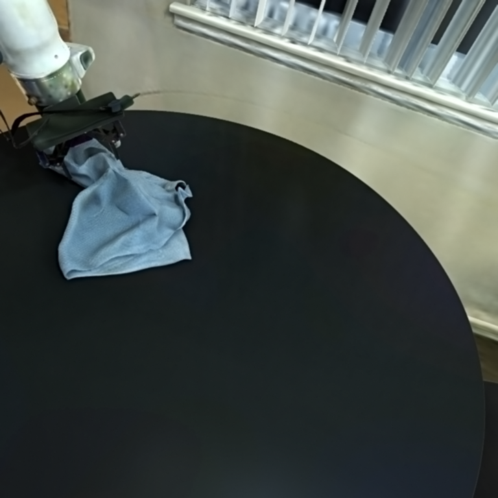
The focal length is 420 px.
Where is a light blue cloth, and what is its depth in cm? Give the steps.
Position in the image: (118, 240)
Edges: (72, 208), (189, 211)
Size in the image = √((189 - 72)² + (211 - 208)²) = 117 px
Actual size ≈ 21.1 cm
Distance = focal length × actual size / size in the image = 420 × 21.1 / 117 = 75.7 cm
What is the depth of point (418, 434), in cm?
62.8
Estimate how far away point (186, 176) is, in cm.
90.8
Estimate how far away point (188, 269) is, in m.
0.740
